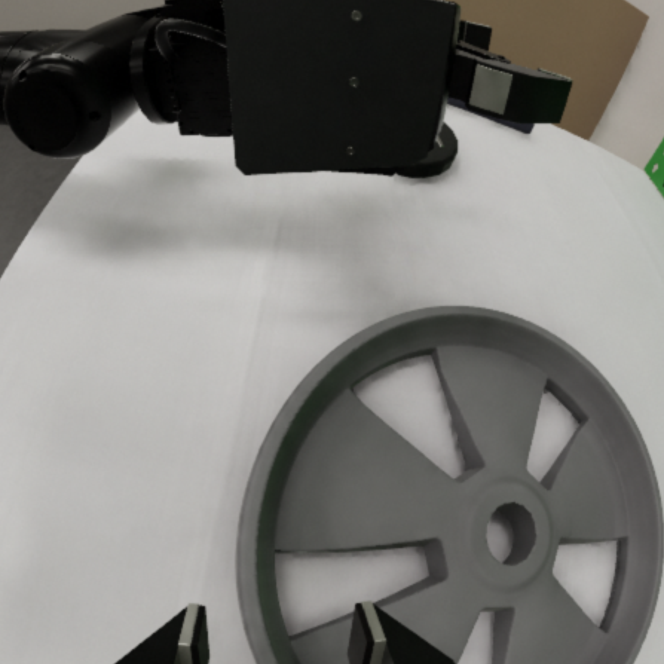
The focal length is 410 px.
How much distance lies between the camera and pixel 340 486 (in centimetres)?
20.5

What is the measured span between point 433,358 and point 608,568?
21.1cm

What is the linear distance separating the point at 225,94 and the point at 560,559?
1.164 feet

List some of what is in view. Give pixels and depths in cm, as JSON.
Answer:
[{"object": "gray spoked wheel", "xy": [334, 485], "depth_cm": 20.5}]

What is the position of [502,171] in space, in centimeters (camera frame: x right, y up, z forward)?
(21.8, 19.7, 45.8)

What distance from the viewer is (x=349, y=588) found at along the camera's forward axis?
191 millimetres

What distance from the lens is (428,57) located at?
0.451 feet

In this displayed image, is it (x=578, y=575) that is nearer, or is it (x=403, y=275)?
(x=578, y=575)

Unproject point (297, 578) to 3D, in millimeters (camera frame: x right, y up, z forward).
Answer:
(-13, -130, 189)

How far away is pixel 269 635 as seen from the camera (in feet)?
0.469

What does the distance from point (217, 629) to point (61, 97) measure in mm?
299

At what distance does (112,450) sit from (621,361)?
425 mm

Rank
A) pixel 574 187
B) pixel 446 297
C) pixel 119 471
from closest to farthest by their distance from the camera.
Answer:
1. pixel 119 471
2. pixel 446 297
3. pixel 574 187

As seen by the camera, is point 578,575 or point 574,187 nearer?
point 578,575

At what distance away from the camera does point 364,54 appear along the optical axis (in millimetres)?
137

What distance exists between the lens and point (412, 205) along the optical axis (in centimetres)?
37.4

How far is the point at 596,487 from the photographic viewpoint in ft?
0.755

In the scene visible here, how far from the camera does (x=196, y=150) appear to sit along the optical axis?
1.211 feet
